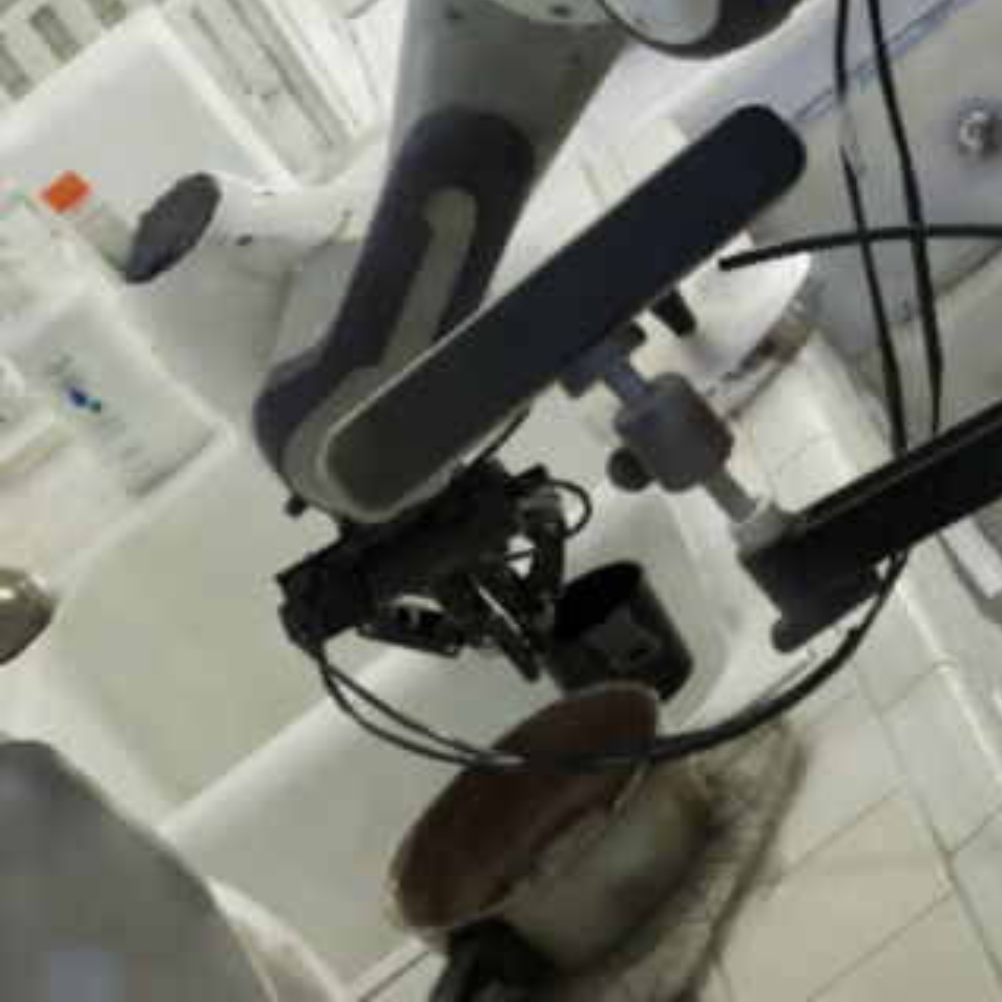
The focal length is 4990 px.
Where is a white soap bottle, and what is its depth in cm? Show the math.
Pixel: (115, 411)
Edge pixels: (42, 400), (128, 324)
Apparent span = √((128 − 42)² + (400 − 324)²) = 115 px
Actual span ≈ 7.2 cm
Depth = focal length × actual span ÷ apparent span = 4990 × 7.2 ÷ 115 = 312.4 cm
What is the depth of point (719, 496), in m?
1.513
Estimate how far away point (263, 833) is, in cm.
276.0
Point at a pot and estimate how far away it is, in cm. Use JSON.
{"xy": [606, 893], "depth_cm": 221.2}
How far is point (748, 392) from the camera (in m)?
2.644
